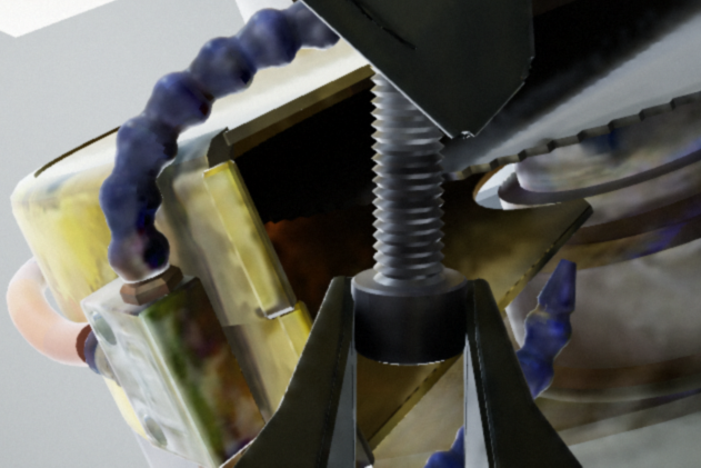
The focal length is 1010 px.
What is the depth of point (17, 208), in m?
0.356
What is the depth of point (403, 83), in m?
0.111
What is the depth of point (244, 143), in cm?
65.3
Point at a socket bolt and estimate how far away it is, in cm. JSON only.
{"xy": [419, 296], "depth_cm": 13.0}
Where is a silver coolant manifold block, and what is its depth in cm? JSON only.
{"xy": [194, 370], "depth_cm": 26.7}
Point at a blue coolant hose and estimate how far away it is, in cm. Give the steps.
Pixel: (548, 319)
Opposite edges: (525, 318), (570, 337)
Size in the image = √((570 − 525)² + (337 − 318)²) = 49 px
Real size ≈ 1.6 cm
Distance = focal length × real size ÷ size in the image = 1010 × 1.6 ÷ 49 = 33.0 cm
